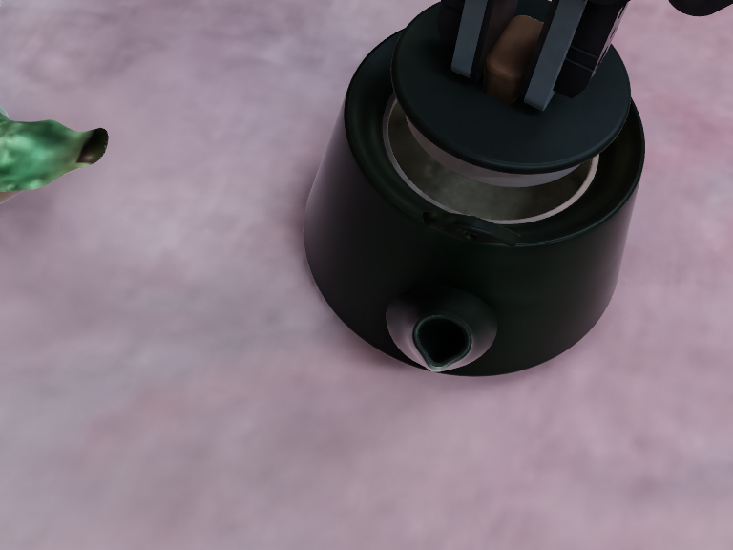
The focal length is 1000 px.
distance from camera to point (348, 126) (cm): 26
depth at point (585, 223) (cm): 25
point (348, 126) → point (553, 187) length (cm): 9
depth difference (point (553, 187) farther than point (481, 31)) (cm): 9
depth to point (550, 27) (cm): 22
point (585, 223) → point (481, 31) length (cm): 6
